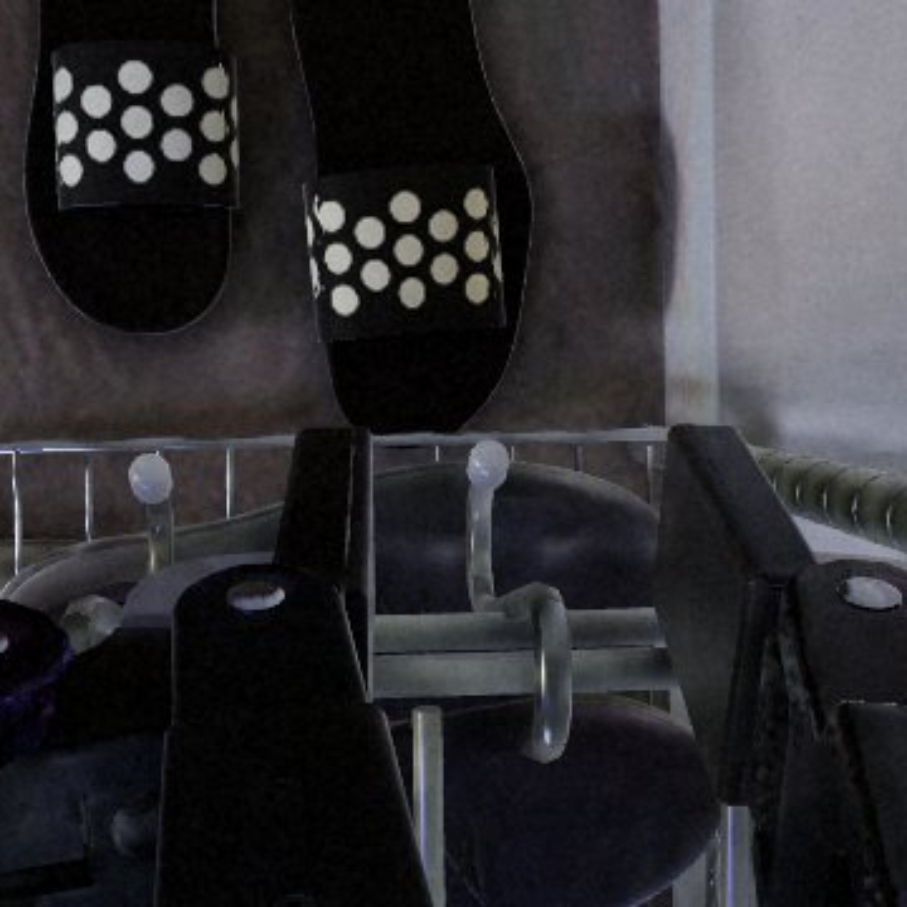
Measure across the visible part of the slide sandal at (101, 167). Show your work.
Actual size ≈ 10.9 cm
Opposite edges: (25, 167), (238, 167)
Size in the image = 238 - 25 = 213 px
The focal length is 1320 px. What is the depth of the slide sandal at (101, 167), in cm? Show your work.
Depth = focal length · actual size / size in the image = 1320 · 10.9 / 213 = 67.5 cm
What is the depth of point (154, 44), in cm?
63.7
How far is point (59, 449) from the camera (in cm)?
56.2
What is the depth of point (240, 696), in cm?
8.1
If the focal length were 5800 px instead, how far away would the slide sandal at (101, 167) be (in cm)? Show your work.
Depth = focal length · actual size / size in the image = 5800 · 10.9 / 213 = 296.8 cm
